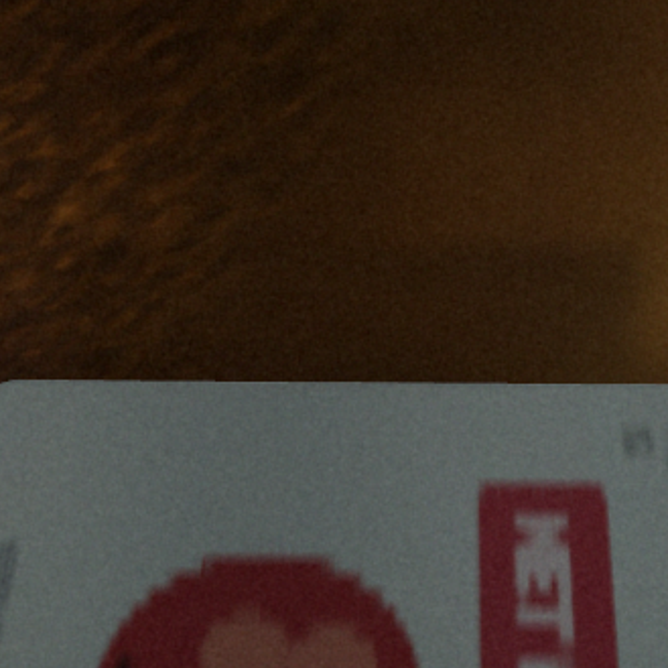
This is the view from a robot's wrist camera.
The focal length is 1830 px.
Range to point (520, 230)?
~14.2 cm
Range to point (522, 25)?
~13.1 cm
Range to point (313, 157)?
~13.7 cm
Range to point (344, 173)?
~13.8 cm
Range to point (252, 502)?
~10.1 cm
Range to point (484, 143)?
~13.7 cm
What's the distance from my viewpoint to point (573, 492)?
~10.0 cm
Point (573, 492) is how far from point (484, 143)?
~4.3 cm
